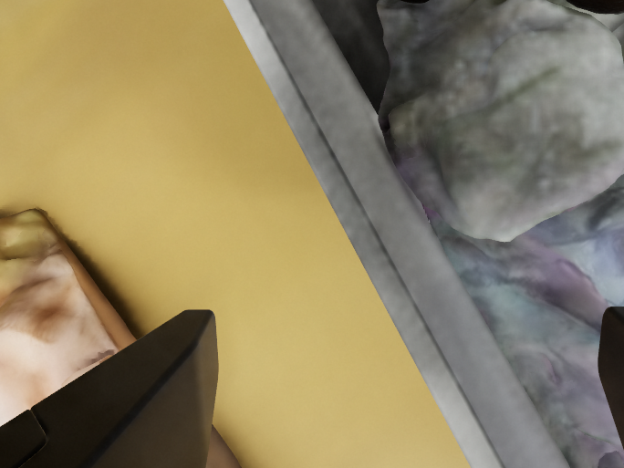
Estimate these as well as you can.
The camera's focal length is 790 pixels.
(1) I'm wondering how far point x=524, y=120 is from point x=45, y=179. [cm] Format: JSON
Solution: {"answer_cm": 23.0}
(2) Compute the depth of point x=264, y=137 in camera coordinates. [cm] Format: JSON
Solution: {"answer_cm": 33.7}
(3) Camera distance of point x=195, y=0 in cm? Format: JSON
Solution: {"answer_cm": 35.4}
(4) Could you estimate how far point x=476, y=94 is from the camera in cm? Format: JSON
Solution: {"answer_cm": 23.7}
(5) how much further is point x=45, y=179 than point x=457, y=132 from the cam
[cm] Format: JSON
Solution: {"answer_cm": 12.8}
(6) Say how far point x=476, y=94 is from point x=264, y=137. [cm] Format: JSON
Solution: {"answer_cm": 12.2}
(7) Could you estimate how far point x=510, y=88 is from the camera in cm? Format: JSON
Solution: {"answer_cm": 22.4}
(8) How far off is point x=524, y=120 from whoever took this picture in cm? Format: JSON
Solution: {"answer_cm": 22.5}
